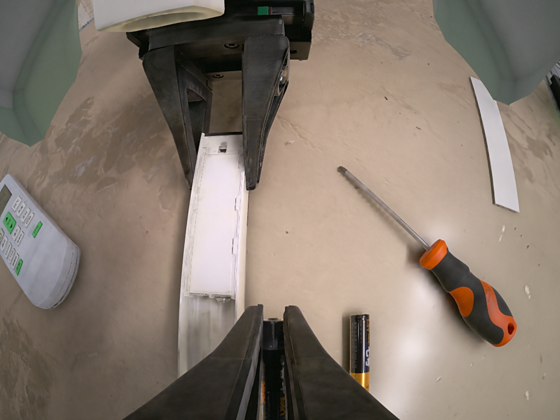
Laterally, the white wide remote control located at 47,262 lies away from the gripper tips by 0.14 m to the left.
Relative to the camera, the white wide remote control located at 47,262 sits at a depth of 0.12 m.
